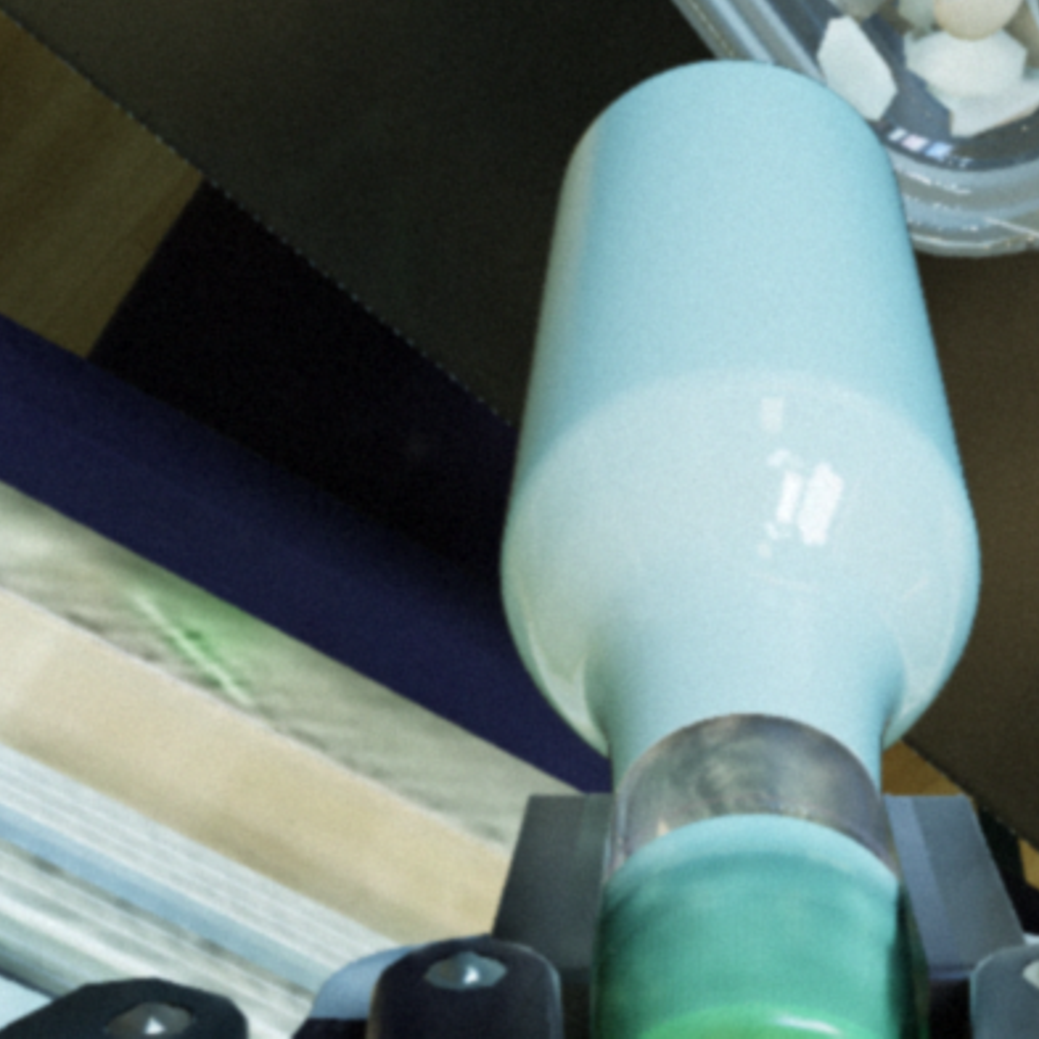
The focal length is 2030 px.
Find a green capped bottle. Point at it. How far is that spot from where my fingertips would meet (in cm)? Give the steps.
Where the fingertips would meet: pixel (746, 899), depth: about 17.5 cm
Green capped bottle: pixel (733, 284), depth: about 20.8 cm
Ahead = object depth - fingertip depth = 20.8 - 17.5 = 3.3 cm
Right of the fingertips: about -0.1 cm
Down from the fingertips: about -5.3 cm
Straight-line distance = sqrt(ahead^2 + right^2 + down^2) = sqrt(3.3^2 + (-0.1)^2 + (-5.3)^2) = 6.2 cm
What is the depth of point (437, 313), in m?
0.42
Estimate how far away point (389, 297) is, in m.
0.41
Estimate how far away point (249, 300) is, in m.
0.57
